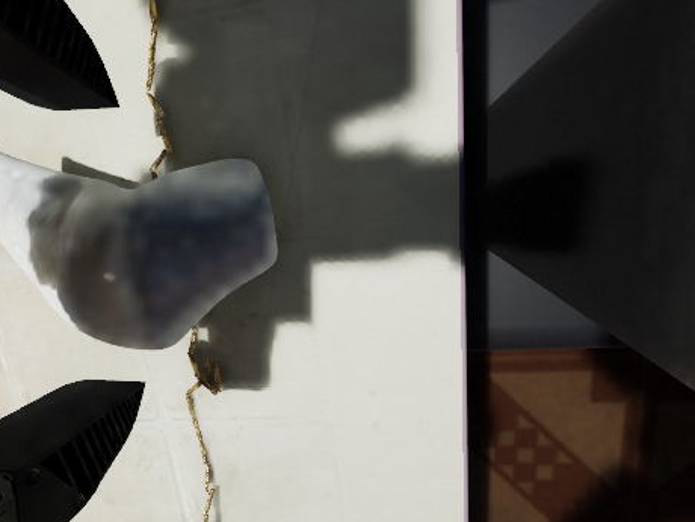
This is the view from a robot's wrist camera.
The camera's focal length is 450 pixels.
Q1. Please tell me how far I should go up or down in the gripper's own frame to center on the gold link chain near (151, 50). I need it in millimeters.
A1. Up: 84 millimeters.

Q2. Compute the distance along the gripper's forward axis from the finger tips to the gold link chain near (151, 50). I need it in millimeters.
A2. About 26 millimeters.

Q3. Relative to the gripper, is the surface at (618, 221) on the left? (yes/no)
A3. No.

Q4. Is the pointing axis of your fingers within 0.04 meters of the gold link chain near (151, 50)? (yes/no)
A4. No.

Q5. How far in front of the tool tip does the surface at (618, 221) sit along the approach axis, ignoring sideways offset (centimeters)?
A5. About 5.0 centimeters.

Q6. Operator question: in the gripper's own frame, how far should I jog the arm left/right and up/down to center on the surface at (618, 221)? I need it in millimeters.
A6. Right: 201 millimeters; up: 13 millimeters.

